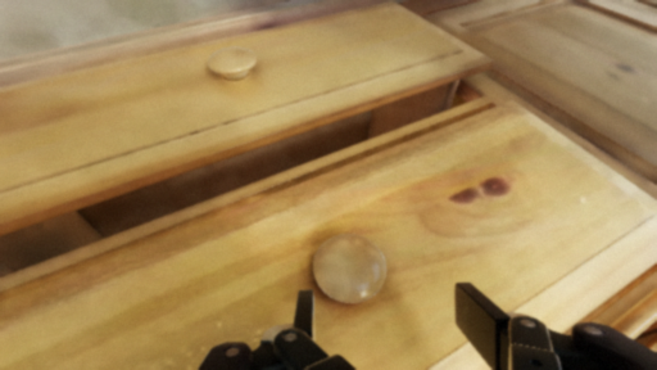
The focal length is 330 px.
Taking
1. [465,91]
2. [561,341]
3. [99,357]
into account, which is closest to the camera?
[561,341]

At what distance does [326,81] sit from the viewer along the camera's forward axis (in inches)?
12.64

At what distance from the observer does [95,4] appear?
0.434 metres

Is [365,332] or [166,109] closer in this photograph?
[365,332]

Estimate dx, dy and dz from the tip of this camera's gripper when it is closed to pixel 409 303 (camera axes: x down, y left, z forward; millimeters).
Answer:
(18, -25, 43)

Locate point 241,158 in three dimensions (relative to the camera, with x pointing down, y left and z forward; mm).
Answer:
(-41, 135, 508)

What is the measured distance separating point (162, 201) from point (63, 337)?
1.045 ft

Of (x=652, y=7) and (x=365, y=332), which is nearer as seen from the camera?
(x=365, y=332)

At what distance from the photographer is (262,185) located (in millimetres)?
294

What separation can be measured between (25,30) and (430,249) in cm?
55.5

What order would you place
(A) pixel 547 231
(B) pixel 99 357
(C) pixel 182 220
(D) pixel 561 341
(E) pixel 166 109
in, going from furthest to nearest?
(E) pixel 166 109 → (C) pixel 182 220 → (A) pixel 547 231 → (B) pixel 99 357 → (D) pixel 561 341

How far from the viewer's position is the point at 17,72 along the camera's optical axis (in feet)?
1.244

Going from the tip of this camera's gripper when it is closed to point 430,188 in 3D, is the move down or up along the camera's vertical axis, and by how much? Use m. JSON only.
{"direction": "up", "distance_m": 0.055}

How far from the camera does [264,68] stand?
336 mm

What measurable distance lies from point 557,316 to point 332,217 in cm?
16.0

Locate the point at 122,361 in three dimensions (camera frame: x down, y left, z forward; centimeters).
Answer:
(10.0, 11.7, 18.5)

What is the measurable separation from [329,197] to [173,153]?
12.9 cm

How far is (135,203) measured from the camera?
46.9 centimetres

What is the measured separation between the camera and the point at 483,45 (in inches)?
18.11

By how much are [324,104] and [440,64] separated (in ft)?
0.471

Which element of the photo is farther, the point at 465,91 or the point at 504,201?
the point at 465,91

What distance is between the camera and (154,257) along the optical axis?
229 mm

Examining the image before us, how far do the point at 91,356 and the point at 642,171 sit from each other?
0.472 meters

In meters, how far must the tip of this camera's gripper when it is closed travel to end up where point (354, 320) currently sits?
0.046

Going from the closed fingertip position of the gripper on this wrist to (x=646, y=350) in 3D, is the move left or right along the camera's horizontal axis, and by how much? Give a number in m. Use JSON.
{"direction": "right", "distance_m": 0.067}

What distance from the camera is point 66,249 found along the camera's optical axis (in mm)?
367

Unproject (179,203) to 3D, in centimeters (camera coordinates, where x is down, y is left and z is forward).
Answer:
(2.9, 23.4, 50.9)
